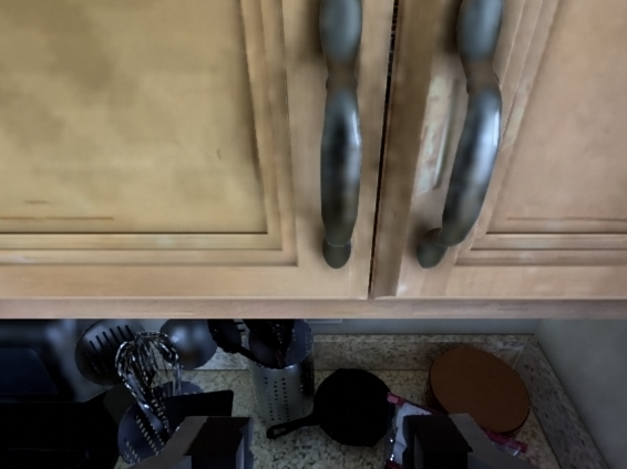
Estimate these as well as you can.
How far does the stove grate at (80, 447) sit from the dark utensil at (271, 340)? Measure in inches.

Approx. 14.7 in

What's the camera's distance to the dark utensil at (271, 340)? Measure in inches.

Approx. 21.5 in

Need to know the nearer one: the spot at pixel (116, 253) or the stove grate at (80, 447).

The spot at pixel (116, 253)

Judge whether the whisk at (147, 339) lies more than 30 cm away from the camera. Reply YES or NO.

YES

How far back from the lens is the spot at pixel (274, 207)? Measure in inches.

Approx. 7.2 in

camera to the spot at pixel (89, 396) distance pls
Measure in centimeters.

Approx. 57.8 cm

